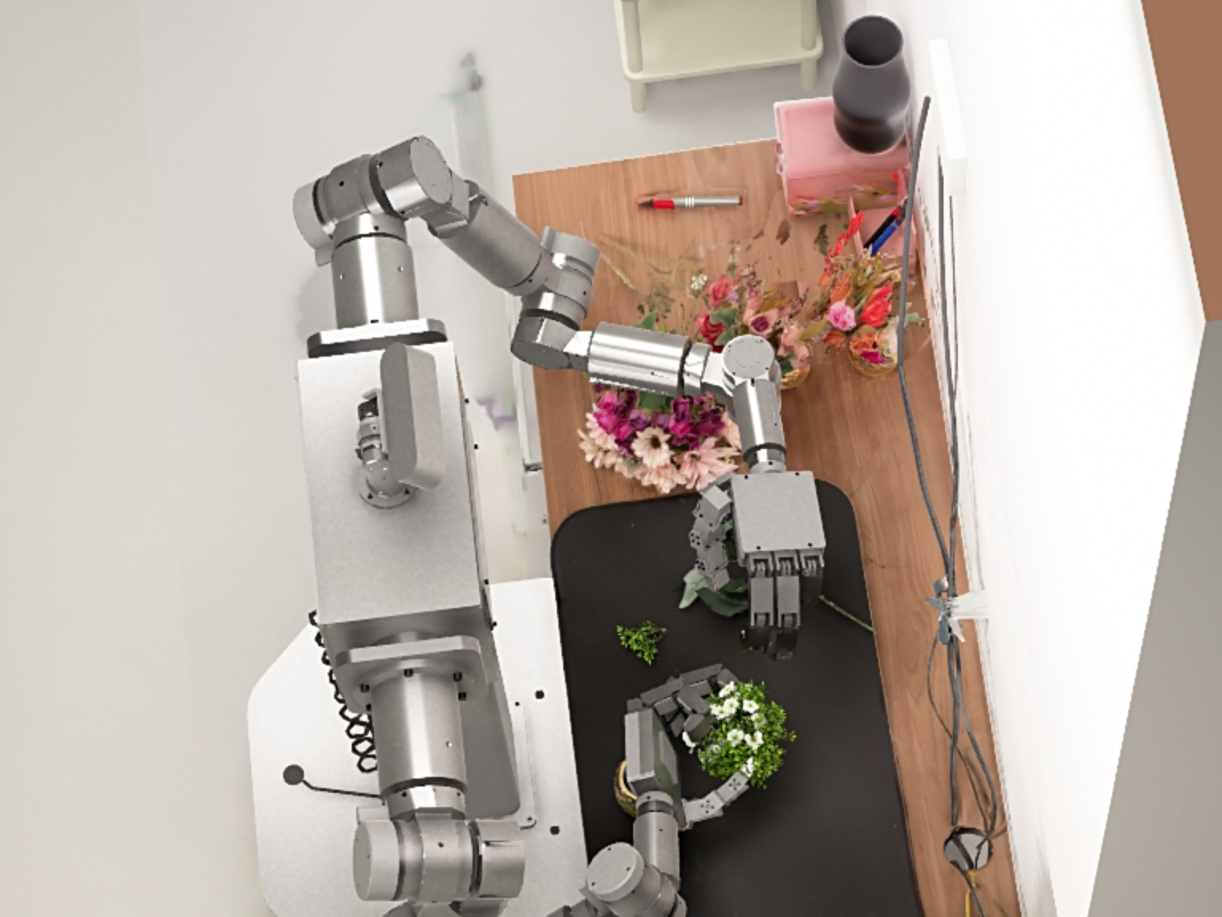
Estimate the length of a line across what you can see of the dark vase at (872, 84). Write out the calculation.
True size ~ 9.4 cm
Edges: (832, 84), (909, 84)
Size in the image = 909 - 832 = 77 px
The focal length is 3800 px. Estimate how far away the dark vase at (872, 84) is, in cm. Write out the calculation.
Distance = focal length * true size / size in the image = 3800 * 9.4 / 77 = 463.9 cm
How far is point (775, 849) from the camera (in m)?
4.494
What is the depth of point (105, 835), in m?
5.337
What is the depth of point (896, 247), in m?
4.818
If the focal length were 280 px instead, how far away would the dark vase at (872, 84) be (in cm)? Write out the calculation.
Distance = focal length * true size / size in the image = 280 * 9.4 / 77 = 34.2 cm
